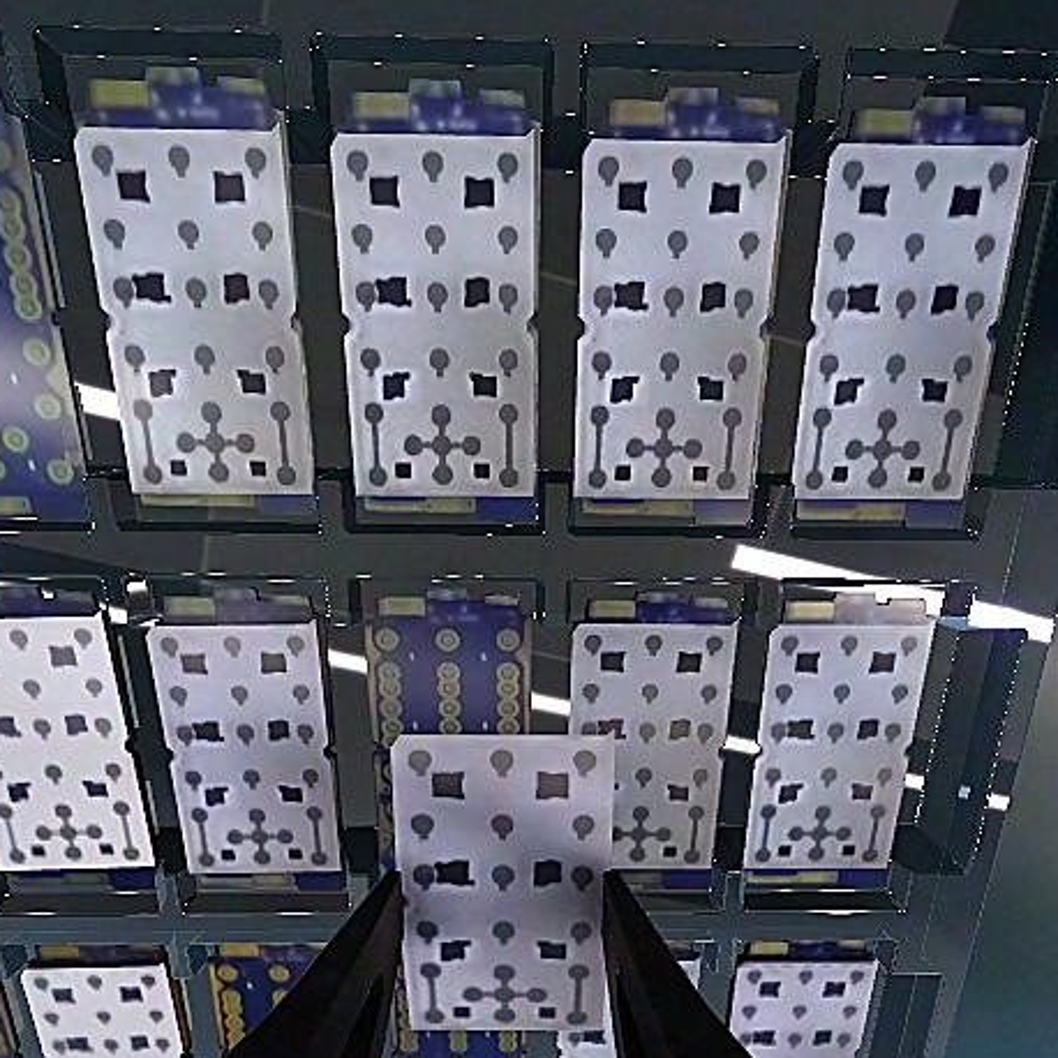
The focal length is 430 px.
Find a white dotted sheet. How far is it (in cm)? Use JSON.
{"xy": [527, 922], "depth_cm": 9.0}
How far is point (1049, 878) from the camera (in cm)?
14.7
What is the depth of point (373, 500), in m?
0.107
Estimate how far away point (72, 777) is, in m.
0.119
